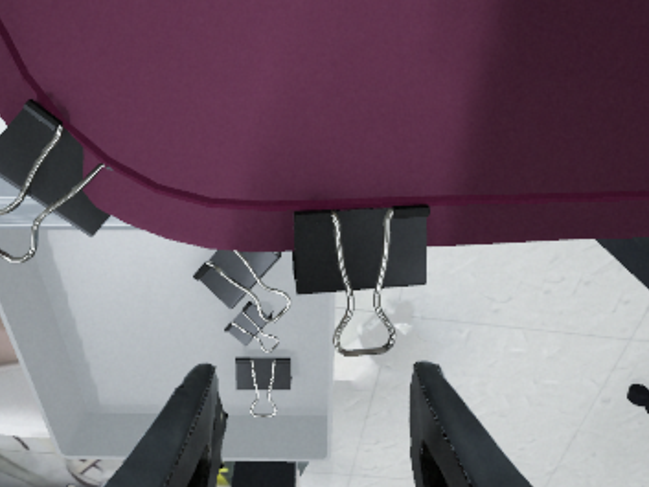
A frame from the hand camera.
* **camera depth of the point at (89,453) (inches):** 9
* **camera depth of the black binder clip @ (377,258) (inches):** 3
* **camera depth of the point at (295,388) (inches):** 9
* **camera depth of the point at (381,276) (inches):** 3
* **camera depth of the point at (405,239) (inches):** 3
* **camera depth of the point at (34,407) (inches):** 14
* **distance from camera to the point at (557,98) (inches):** 3
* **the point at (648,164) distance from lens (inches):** 3
